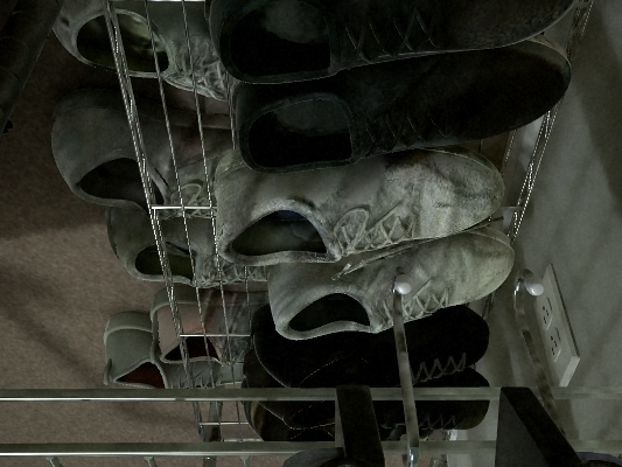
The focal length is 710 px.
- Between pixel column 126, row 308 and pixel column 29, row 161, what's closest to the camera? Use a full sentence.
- Checking pixel column 126, row 308 against pixel column 29, row 161, the one with less depth is pixel column 29, row 161.
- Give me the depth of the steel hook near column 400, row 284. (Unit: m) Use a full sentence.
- The steel hook near column 400, row 284 appears at a camera distance of 0.239 m.
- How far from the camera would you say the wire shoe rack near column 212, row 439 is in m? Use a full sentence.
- From where the picture was taken, the wire shoe rack near column 212, row 439 is about 1.169 m away.
